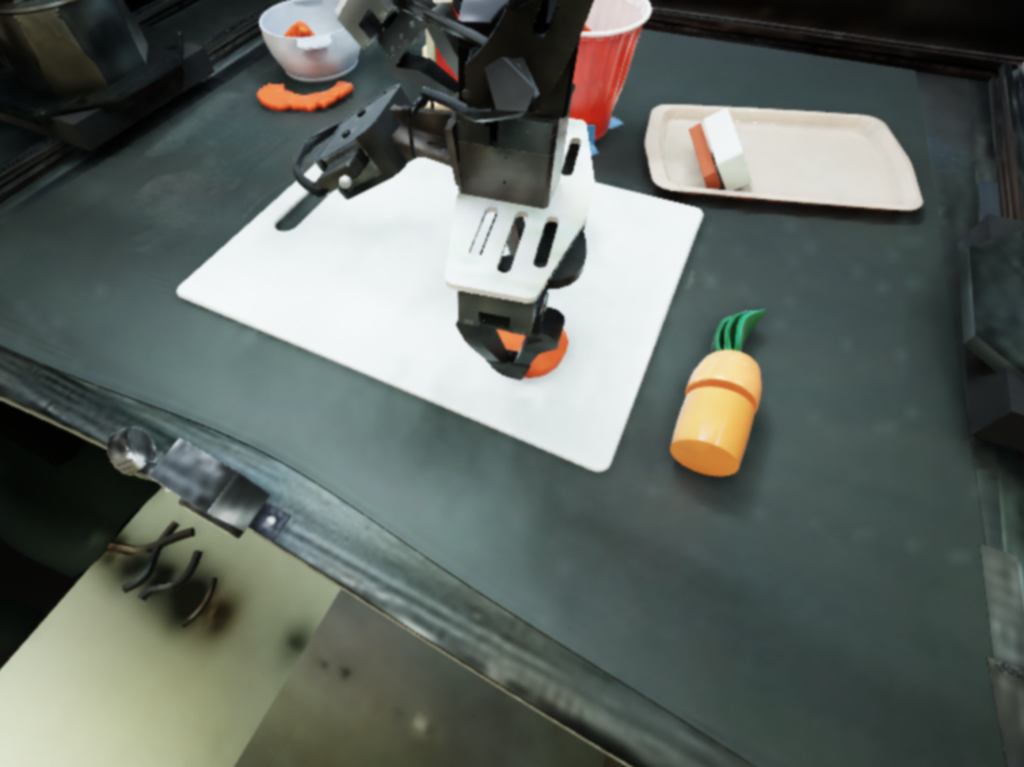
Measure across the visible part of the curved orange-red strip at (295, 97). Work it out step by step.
True size ≈ 9.9 cm
Edge pixels: (258, 98), (343, 96)
Apparent size = √((343 − 258)² + (98 − 96)²) = 85 px
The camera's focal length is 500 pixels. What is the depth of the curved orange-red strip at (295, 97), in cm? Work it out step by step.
Distance from the camera = focal length × true size / apparent size = 500 × 9.9 / 85 = 58.2 cm
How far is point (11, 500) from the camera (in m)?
0.84
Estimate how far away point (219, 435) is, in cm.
34.0
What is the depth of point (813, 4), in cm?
57.9
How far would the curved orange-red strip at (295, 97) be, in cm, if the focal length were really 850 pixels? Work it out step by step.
Distance from the camera = focal length × true size / apparent size = 850 × 9.9 / 85 = 99.0 cm
